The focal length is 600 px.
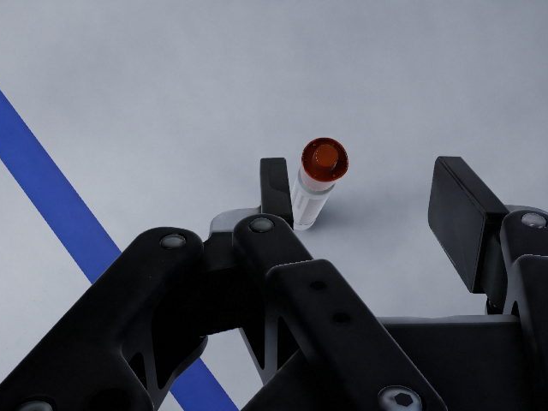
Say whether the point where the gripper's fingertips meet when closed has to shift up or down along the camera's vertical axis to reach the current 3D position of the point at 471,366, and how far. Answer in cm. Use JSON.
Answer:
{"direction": "down", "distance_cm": 3.0}

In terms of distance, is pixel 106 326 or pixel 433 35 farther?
pixel 433 35

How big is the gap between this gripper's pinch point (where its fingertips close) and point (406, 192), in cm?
18.8

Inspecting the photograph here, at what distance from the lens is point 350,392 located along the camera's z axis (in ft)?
0.257

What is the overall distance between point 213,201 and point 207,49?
0.315 ft

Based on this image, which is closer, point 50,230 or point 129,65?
point 50,230

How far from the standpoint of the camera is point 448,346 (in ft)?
0.315

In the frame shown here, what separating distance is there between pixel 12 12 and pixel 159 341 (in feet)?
1.033

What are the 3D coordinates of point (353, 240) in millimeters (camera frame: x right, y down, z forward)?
(46, 20, 348)

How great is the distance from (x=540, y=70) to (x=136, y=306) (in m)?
0.346

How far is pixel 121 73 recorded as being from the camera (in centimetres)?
36.3

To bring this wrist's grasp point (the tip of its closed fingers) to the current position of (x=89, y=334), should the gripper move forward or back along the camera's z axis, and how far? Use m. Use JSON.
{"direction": "back", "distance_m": 0.081}

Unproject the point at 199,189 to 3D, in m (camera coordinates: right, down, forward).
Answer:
(-0.043, -0.009, 0.350)

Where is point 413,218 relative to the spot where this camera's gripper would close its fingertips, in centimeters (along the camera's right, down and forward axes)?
(5.7, 1.3, 17.7)

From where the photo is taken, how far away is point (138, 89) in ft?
1.186

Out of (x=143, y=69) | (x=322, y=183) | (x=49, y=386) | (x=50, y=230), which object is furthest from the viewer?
(x=143, y=69)

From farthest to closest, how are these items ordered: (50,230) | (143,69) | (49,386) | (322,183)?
(143,69) → (50,230) → (322,183) → (49,386)

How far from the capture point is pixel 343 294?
0.317ft

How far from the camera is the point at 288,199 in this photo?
0.142 meters

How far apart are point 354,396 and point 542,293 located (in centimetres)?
4.0

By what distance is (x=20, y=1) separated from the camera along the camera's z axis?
370 mm

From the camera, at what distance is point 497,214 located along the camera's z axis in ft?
0.449

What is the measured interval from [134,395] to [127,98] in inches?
11.82

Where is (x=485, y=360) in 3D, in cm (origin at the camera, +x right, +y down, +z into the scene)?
(3.3, 2.4, 9.3)

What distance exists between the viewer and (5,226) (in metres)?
0.341

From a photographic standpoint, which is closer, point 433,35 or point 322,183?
point 322,183
